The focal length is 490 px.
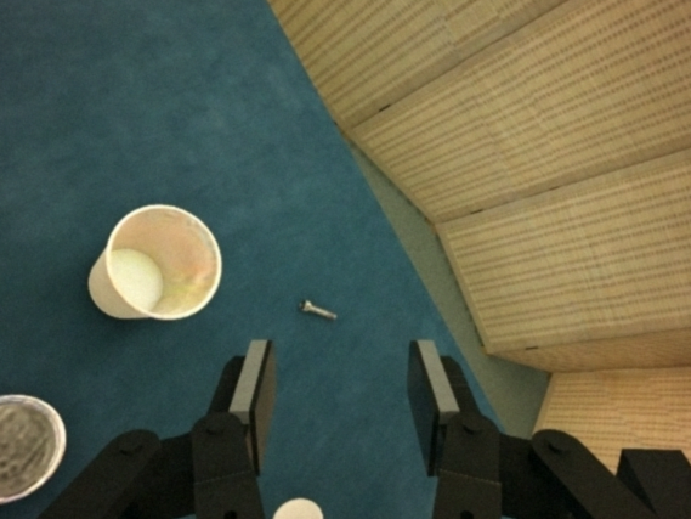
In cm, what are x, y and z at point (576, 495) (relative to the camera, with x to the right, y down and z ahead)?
(4.7, 4.8, 10.1)

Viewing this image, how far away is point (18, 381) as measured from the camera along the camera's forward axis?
1.056 ft

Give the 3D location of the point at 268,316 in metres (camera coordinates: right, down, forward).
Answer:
(-0.071, 0.053, 0.457)

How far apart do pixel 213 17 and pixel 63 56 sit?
157 mm

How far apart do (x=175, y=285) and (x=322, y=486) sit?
0.234 meters

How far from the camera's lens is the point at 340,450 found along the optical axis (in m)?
0.478

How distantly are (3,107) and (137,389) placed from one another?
8.90 inches

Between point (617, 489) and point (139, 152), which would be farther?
point (139, 152)

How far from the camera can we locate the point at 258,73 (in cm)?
50.8

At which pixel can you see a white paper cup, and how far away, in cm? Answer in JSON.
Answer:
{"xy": [183, 258], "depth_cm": 36.7}

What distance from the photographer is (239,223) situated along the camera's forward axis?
1.500 feet

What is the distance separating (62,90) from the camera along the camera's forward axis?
0.379 m

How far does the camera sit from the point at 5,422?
28.7 cm

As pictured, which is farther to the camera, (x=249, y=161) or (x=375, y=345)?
(x=375, y=345)

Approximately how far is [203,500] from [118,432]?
1.007 feet

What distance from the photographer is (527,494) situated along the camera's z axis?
114 millimetres

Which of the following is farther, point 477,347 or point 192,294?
point 477,347

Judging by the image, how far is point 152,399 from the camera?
375 mm
